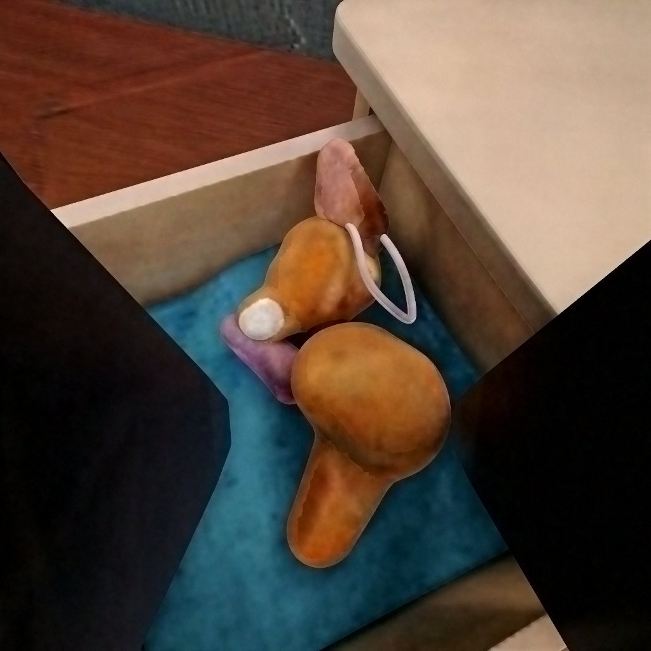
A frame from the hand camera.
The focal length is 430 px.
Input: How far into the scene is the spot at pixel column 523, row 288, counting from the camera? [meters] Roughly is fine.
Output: About 0.08 m
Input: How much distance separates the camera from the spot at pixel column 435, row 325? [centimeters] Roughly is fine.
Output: About 12 cm
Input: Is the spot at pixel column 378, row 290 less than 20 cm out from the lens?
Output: Yes
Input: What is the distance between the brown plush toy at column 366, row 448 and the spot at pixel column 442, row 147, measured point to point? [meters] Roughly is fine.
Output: About 0.06 m
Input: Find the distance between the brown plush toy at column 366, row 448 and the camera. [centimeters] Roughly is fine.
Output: About 9 cm
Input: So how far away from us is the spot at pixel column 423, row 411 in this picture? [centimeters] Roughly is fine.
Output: About 9 cm
